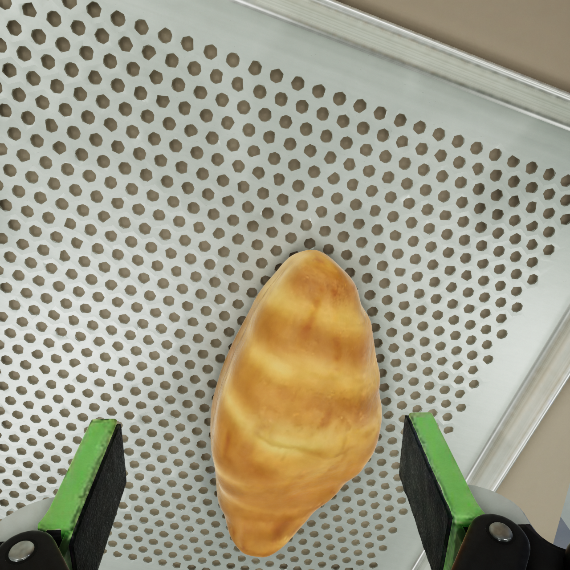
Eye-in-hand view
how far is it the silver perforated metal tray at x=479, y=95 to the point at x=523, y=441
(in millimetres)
157 mm
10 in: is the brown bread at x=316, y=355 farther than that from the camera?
nope
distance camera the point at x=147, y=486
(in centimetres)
25.0 cm
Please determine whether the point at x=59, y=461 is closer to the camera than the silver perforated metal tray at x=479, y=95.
nope
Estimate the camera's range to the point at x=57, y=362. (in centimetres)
22.0 cm
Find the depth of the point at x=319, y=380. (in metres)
0.181 m
